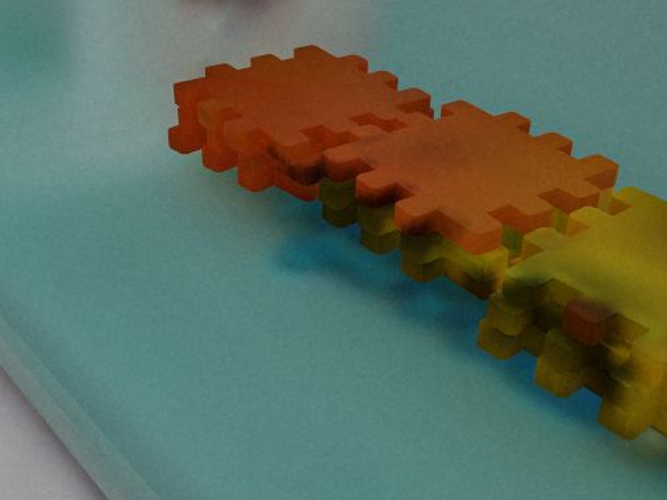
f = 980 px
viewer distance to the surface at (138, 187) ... 23.6 cm
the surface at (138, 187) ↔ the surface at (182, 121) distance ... 2.3 cm
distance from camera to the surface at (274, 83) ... 25.2 cm
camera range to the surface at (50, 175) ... 23.2 cm
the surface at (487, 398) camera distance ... 17.3 cm
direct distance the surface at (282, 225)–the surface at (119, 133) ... 5.4 cm
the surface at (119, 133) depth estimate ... 24.8 cm
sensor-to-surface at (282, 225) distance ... 22.4 cm
